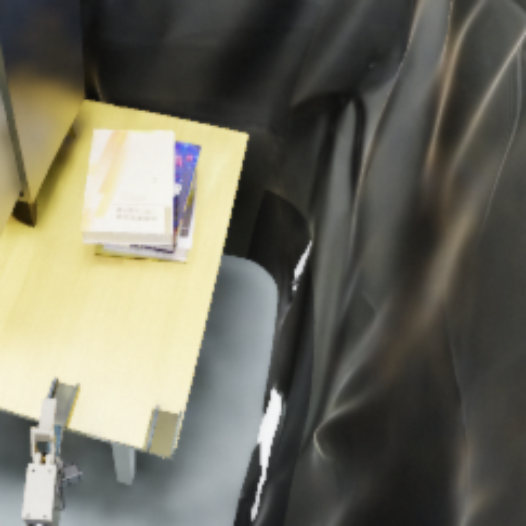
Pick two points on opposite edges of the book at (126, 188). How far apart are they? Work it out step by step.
Actual size ≈ 16.1 cm
Opposite edges: (87, 188), (173, 188)
Apparent size = 173 − 87 = 86 px
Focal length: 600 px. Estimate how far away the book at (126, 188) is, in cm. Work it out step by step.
Depth = focal length × actual size / apparent size = 600 × 16.1 / 86 = 112.3 cm
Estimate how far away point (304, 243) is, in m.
1.752
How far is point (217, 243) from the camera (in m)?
1.191
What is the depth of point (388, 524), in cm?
86.3
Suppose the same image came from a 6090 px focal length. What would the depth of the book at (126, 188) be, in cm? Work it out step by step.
Depth = focal length × actual size / apparent size = 6090 × 16.1 / 86 = 1140.1 cm
